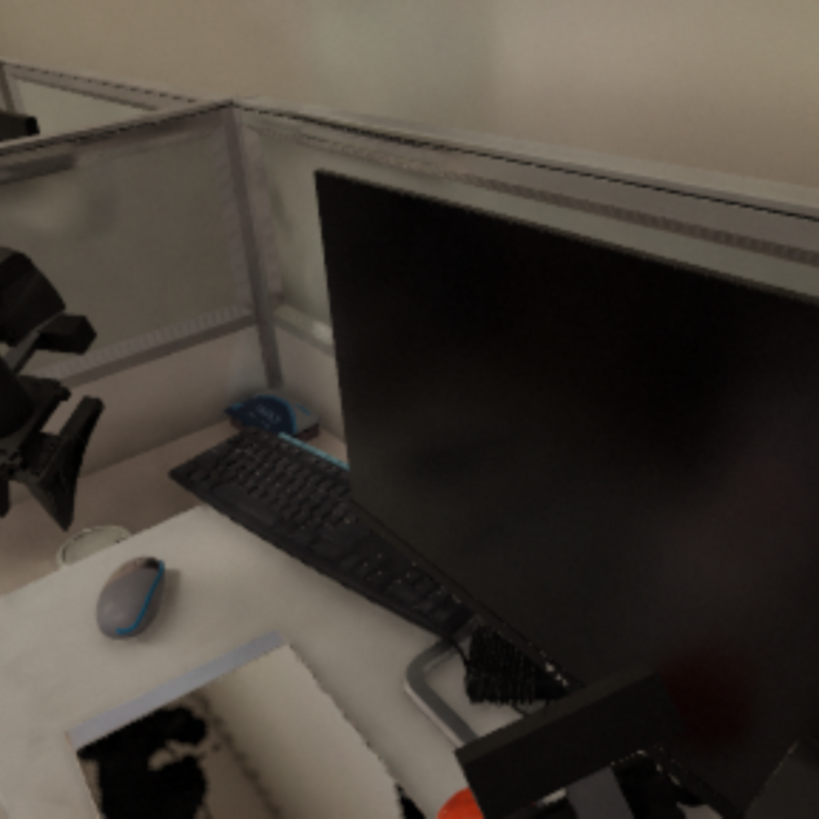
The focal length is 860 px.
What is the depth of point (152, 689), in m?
0.744
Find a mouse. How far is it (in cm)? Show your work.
Pixel: (118, 607)
Edges: (111, 639), (152, 557)
Size in pixels = √((152 − 111)² + (639 − 557)²) = 92 px
True size ≈ 9.4 cm
Distance = focal length × true size / size in pixels = 860 × 9.4 / 92 = 87.9 cm
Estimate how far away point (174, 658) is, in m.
0.783
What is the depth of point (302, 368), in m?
1.219
